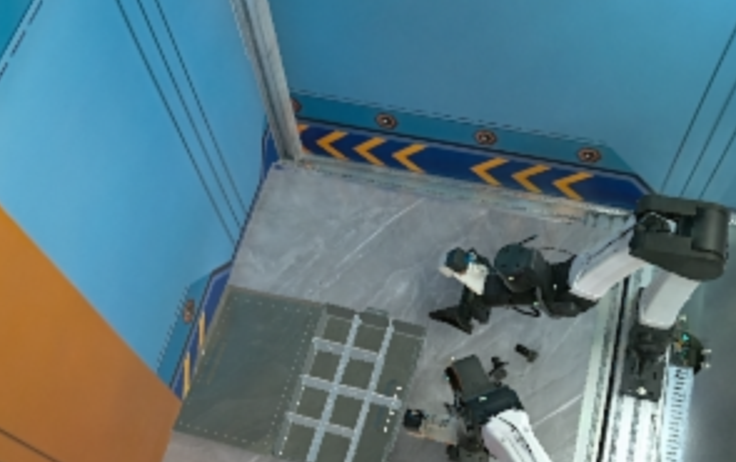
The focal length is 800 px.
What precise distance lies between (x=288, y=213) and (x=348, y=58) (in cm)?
33.5

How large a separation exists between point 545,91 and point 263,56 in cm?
49.7

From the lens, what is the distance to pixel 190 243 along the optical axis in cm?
136.8

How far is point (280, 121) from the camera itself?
1614 millimetres

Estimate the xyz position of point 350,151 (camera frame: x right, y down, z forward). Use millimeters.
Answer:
(-36, -162, 1700)

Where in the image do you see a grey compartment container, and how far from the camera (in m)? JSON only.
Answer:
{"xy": [245, 383], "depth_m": 1.424}

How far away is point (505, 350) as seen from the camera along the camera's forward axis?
56.33 inches

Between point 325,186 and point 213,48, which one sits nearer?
point 213,48

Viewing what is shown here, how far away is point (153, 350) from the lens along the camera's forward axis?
50.60 inches

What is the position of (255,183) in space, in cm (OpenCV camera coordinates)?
(-22.4, -9.0, 162.1)

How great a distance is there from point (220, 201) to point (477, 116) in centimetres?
49.5

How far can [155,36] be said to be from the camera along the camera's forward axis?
115.1 cm

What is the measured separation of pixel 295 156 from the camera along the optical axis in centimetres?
171.2

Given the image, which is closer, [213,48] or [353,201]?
[213,48]

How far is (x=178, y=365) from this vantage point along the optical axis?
1386 mm

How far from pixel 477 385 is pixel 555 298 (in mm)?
218

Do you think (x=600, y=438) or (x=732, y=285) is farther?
(x=732, y=285)

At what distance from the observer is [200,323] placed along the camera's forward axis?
1.455 m
